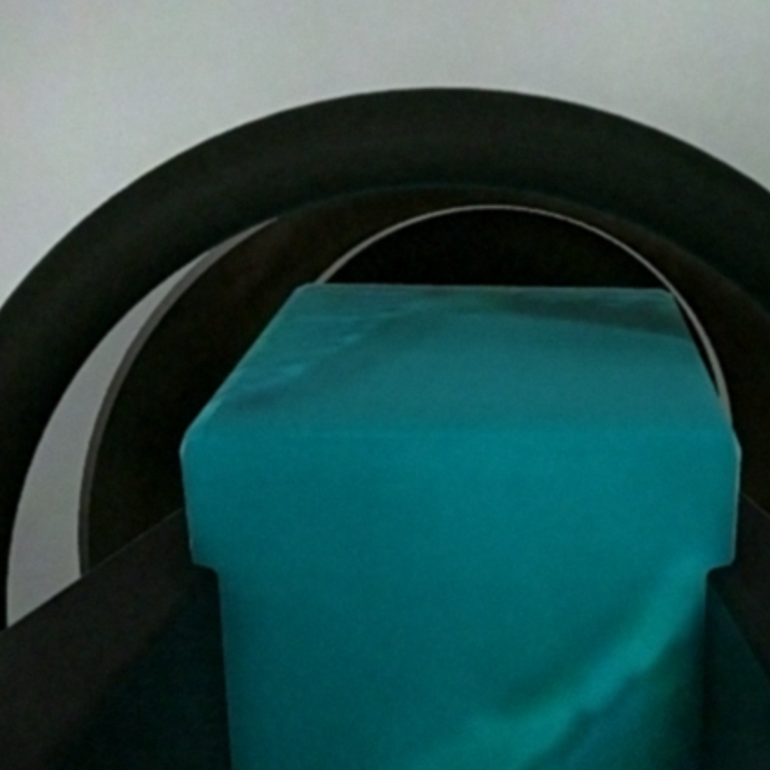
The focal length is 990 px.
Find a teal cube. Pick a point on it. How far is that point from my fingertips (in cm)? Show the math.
Where the fingertips would meet: pixel (469, 516), depth ~ 9.0 cm
Teal cube: pixel (532, 505), depth ~ 6.7 cm
Forward = object depth - fingertip depth = 6.7 - 9.0 = -2.3 cm
Right of the fingertips ~ 0.6 cm
Down from the fingertips ~ -0.4 cm
Straight-line distance = sqrt(forward**2 + right**2 + down**2) = sqrt((-2.3)**2 + 0.6**2 + (-0.4)**2) = 2.4 cm
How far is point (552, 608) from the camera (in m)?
0.07
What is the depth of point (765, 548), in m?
0.07
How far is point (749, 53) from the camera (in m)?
0.17
